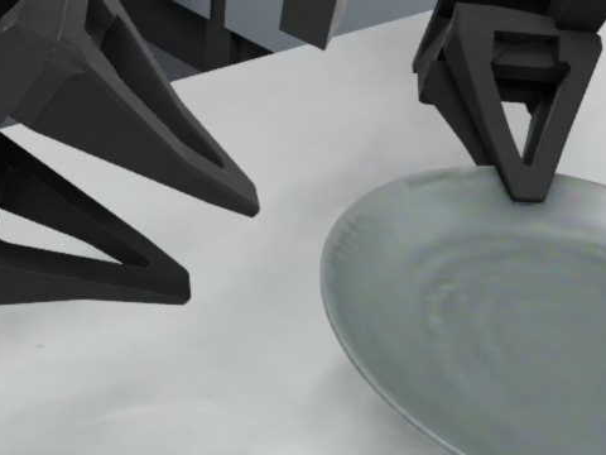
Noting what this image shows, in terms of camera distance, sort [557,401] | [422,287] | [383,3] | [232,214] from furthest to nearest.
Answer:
[383,3] > [232,214] > [422,287] > [557,401]

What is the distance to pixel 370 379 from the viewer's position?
0.25m

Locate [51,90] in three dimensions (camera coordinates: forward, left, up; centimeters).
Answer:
(18.4, 5.3, 2.9)

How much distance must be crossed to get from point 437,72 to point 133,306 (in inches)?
6.93

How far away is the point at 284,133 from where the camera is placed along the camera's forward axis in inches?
21.87

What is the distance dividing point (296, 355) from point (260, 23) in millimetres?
1818

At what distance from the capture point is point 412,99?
0.62 meters

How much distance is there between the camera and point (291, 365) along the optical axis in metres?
0.38

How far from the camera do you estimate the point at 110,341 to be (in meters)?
0.38

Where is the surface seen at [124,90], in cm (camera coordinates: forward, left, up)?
(19.9, 4.1, 3.2)

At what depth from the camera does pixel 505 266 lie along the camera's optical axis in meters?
0.33

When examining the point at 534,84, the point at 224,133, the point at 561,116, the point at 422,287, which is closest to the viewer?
the point at 422,287

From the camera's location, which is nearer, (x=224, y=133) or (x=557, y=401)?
(x=557, y=401)

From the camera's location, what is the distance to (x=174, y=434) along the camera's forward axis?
336mm

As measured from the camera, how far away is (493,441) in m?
0.25

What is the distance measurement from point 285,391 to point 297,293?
6.7cm

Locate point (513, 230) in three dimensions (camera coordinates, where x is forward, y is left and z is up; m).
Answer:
(0.351, -0.087, -0.001)

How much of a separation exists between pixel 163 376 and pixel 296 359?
58 millimetres

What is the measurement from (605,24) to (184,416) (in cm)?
64.0

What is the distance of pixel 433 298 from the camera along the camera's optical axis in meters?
0.31

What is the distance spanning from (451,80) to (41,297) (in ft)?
0.75

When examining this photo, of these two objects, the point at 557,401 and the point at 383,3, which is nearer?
the point at 557,401

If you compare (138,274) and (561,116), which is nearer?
(138,274)
